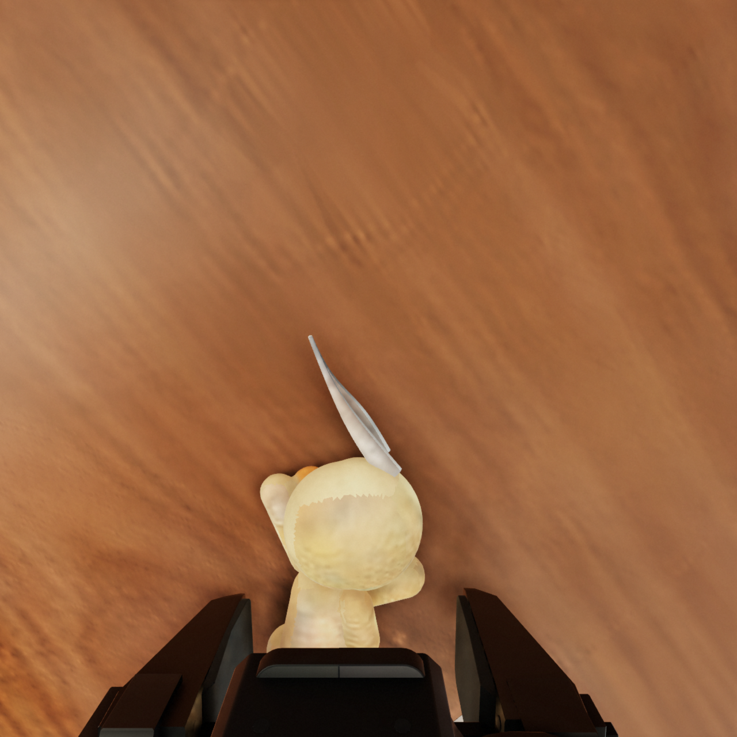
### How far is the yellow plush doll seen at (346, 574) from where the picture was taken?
Roughly 11.0 cm.

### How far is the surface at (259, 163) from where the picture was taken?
Roughly 12.6 cm.

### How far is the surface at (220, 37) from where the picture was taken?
Roughly 12.1 cm.

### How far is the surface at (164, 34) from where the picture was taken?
Roughly 12.1 cm.

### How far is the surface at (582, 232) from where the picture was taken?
Roughly 13.0 cm.

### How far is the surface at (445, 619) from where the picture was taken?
Roughly 14.5 cm.

